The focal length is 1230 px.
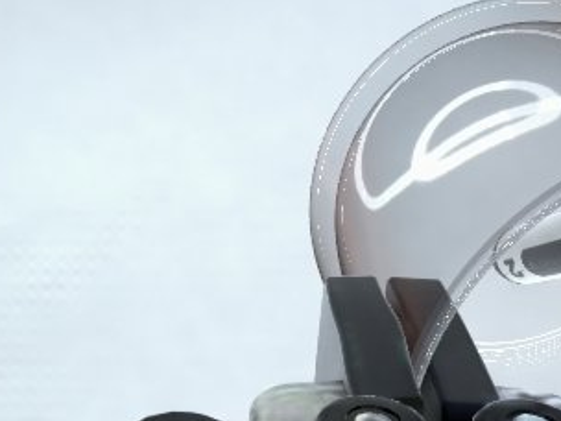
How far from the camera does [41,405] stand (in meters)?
0.291

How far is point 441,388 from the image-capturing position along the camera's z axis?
0.459 feet

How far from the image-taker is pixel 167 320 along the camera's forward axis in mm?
286

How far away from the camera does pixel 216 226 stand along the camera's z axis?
10.97 inches

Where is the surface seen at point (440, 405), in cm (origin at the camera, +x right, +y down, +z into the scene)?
(1.8, 2.2, 13.8)

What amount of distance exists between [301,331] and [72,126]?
0.073 m

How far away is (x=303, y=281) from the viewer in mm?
286

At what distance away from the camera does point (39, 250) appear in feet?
0.907

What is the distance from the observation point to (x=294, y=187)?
277 millimetres

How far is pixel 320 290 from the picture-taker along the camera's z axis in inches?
11.31

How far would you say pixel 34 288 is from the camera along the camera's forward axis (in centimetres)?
28.0

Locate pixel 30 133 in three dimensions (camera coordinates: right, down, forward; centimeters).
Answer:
(-5.4, -1.7, 26.6)

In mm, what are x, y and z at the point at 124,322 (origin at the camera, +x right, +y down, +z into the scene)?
(-36, 26, 285)
